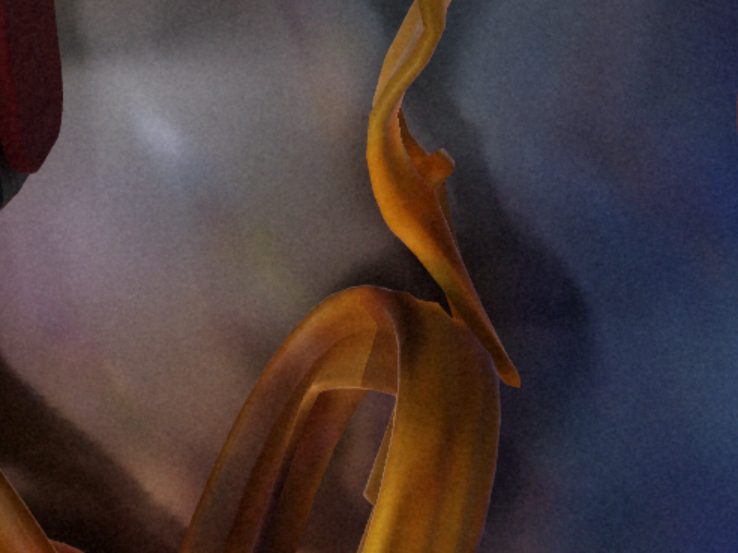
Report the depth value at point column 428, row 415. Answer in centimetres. 16.4 centimetres.
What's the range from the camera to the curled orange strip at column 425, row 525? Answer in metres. 0.158 metres.
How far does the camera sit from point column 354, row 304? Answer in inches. 7.5 inches.
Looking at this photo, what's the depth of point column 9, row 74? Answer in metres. 0.136 metres.
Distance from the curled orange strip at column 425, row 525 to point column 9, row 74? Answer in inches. 3.2 inches.
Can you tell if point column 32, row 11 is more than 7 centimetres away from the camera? Yes.
